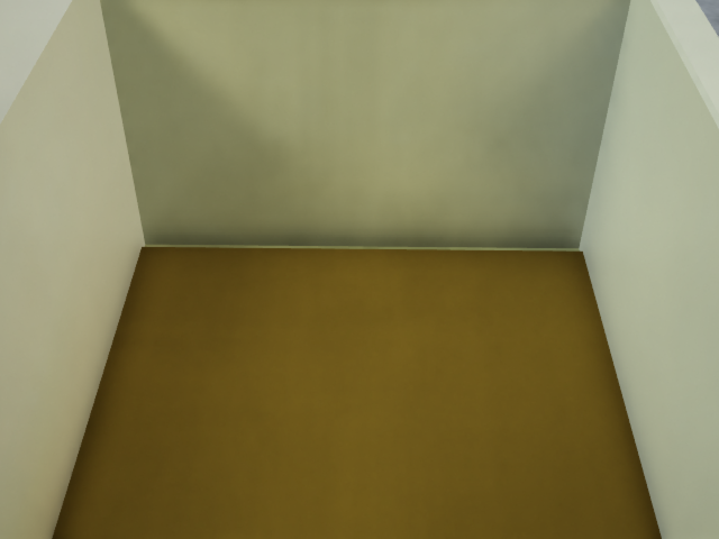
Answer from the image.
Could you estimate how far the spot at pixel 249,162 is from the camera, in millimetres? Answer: 292 mm or so.
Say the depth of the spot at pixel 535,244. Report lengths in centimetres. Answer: Maybe 31.3 cm.
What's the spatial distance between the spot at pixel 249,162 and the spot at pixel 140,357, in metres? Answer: Roughly 0.070 m in a straight line.
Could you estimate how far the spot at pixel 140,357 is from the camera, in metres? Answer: Its depth is about 0.270 m.
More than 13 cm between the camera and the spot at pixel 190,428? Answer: yes
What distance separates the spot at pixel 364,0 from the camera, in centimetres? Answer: 25.6 cm.
